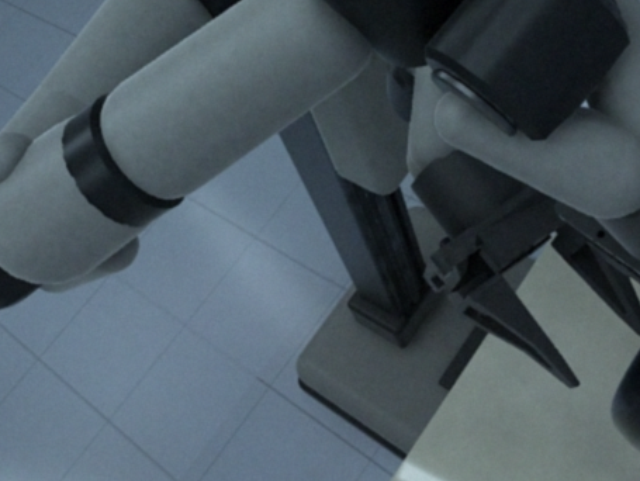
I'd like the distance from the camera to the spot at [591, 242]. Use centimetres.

I'd say 35.3cm.

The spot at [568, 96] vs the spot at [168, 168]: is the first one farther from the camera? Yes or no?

no

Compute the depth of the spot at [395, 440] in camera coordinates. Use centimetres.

Depth: 150.1cm.

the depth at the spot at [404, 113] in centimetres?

I'd say 49.4cm.

